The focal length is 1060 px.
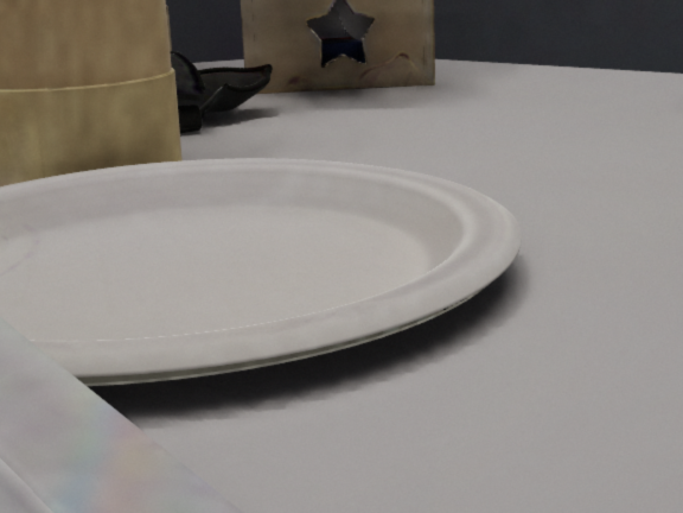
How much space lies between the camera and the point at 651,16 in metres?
1.93

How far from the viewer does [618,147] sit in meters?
0.53

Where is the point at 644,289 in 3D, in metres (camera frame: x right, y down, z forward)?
(0.092, 0.010, 0.318)

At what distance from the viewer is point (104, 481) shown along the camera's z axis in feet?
0.45

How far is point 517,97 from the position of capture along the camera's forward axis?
706mm

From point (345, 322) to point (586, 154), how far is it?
29.1cm

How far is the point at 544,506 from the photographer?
19.9cm

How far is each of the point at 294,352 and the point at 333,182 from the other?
0.586ft

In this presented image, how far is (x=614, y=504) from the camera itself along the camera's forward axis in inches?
7.83

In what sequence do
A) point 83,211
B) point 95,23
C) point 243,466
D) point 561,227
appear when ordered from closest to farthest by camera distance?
point 243,466, point 561,227, point 83,211, point 95,23

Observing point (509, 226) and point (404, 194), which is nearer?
point (509, 226)

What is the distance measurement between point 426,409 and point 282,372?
0.04 metres

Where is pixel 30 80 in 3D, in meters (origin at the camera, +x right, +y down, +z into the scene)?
(-0.131, -0.074, 0.450)

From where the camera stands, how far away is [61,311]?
1.035 ft

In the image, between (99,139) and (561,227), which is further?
(99,139)

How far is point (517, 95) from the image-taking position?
28.22 inches

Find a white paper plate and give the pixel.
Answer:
[192, 248]

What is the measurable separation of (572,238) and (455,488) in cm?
18.5
